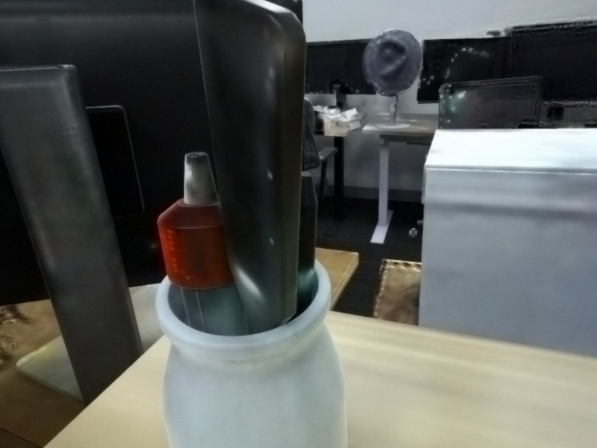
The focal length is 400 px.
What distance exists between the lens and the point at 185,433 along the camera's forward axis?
0.12 m

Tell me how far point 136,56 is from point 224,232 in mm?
382

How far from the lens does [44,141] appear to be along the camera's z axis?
1.117ft

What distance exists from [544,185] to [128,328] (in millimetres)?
471

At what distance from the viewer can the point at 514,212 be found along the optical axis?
45.3 centimetres

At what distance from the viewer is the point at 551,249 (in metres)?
0.45

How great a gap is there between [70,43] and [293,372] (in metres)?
0.43

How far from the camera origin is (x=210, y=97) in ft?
0.25

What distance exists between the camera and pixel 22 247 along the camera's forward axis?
1.565ft

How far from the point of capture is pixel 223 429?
0.364ft

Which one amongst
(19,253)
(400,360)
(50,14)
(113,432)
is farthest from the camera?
(19,253)

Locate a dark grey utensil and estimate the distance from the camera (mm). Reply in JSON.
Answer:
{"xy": [239, 60], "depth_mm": 64}

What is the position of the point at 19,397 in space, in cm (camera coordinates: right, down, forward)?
(-32.4, 20.2, 47.3)

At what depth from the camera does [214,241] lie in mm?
108

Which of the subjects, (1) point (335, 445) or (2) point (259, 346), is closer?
(2) point (259, 346)

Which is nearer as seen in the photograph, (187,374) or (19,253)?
(187,374)

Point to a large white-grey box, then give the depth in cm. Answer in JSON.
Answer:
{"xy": [482, 146], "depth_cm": 57.3}

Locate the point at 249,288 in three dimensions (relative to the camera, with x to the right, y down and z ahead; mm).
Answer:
(-13, 17, 108)

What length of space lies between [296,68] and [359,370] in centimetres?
20.1
